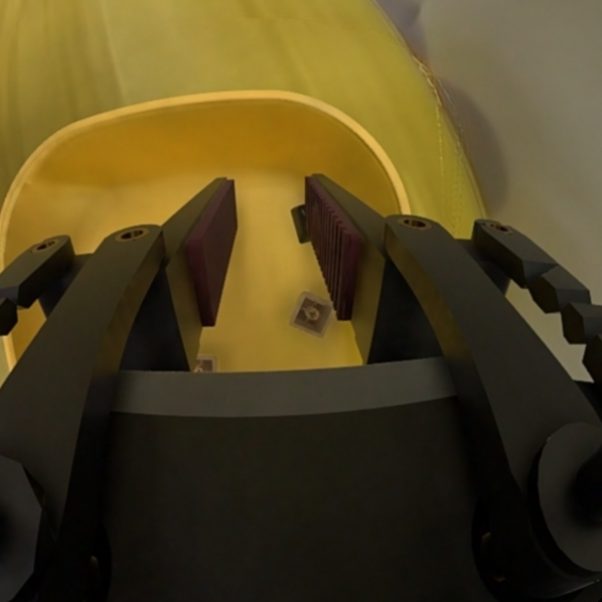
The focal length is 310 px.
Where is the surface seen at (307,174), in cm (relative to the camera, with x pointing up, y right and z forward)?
(5.9, 0.4, 13.6)

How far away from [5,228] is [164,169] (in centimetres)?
7.7

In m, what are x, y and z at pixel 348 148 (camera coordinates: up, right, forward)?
(0.054, 0.018, 0.100)

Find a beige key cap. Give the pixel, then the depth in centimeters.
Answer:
(306, 313), 14.7 centimeters

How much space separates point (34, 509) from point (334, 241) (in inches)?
2.75

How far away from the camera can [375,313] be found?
0.176 ft

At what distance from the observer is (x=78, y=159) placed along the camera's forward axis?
9.4 centimetres

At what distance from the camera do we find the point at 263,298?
150 millimetres

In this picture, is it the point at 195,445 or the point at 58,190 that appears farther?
the point at 58,190

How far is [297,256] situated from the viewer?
15.0 centimetres

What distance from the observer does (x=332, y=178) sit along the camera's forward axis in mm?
126

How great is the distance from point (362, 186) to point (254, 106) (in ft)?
0.16

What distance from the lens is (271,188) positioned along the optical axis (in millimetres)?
144

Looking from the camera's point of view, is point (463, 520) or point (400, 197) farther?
point (400, 197)

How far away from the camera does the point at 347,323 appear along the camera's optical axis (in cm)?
15.0

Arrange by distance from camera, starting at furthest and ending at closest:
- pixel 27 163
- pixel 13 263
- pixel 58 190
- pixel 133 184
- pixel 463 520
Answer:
pixel 133 184 > pixel 58 190 > pixel 27 163 > pixel 13 263 > pixel 463 520

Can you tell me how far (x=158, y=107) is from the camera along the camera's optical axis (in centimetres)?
8.1
